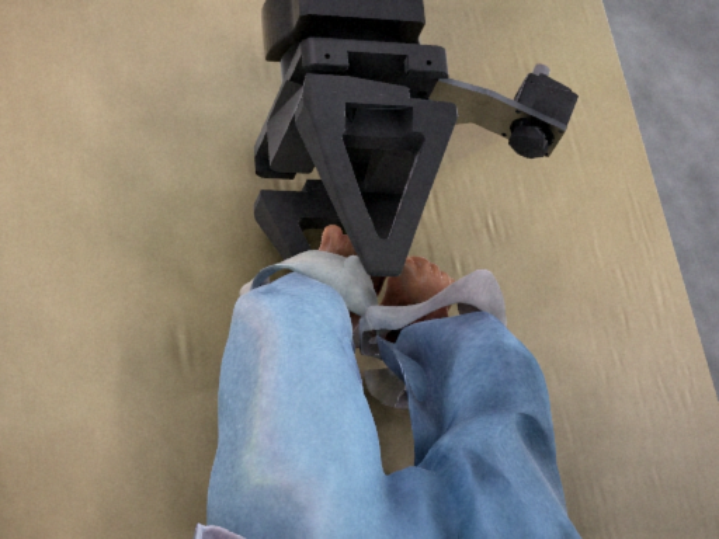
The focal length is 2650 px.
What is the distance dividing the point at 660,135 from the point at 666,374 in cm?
128.6

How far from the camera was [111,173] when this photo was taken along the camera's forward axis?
120.7 cm

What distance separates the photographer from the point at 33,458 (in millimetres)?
1087

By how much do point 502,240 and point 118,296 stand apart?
0.195 metres

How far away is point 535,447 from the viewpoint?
1.084 m

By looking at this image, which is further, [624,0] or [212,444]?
[624,0]

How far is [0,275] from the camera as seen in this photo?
3.766ft

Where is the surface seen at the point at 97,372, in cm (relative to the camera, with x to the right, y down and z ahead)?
(-11.1, 4.4, 112.6)

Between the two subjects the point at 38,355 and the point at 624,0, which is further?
the point at 624,0

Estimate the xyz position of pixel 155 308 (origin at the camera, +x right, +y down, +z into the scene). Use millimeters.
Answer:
(-89, 17, 1159)

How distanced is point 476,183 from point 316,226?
0.109 metres

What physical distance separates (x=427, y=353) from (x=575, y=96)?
161mm

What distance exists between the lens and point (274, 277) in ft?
3.906

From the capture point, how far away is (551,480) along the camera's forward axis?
1.087 metres

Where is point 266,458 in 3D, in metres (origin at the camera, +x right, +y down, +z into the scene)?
(-0.036, 0.073, 1.018)

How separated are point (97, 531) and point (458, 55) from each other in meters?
0.366

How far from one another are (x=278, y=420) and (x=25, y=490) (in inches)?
4.63

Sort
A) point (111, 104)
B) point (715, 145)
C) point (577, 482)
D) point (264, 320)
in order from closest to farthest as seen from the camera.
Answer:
point (264, 320) → point (577, 482) → point (111, 104) → point (715, 145)

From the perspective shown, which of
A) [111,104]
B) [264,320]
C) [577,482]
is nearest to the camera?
[264,320]

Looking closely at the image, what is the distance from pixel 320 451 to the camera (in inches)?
39.83

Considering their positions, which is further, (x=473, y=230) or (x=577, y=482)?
(x=473, y=230)

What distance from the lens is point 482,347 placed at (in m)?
1.073

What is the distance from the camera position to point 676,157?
2467 mm
